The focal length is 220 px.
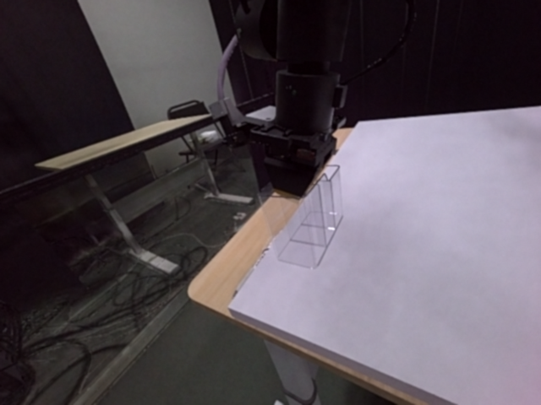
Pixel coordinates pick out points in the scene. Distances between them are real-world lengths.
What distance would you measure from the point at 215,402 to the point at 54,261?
108.1cm

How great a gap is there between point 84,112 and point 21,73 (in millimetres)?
311

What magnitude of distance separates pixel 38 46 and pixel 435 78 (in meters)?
2.34

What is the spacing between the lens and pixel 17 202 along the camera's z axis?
596 millimetres

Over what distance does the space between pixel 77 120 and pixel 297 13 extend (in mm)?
1878

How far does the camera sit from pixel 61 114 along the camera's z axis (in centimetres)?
141.2

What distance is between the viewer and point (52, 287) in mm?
1217

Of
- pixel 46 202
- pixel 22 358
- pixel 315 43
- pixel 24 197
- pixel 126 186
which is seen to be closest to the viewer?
pixel 315 43

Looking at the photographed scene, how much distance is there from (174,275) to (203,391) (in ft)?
2.04

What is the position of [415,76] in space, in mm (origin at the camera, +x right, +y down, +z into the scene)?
(852, -743, 1314)

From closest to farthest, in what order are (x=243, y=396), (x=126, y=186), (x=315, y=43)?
(x=315, y=43) → (x=243, y=396) → (x=126, y=186)

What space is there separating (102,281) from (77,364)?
1.712 ft

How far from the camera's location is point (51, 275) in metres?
1.18

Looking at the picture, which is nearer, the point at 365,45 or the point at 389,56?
the point at 389,56

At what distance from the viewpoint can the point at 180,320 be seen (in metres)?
1.02

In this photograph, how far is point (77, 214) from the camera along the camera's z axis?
5.313ft

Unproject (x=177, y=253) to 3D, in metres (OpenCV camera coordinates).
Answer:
(-0.607, 0.332, 1.453)

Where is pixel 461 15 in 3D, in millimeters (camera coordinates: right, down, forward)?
(1026, -1004, 1198)

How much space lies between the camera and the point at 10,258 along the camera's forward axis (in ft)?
3.61

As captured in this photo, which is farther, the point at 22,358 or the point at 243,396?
the point at 22,358

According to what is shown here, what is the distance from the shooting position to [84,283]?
1.39 m

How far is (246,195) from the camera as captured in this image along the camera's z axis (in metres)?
1.95
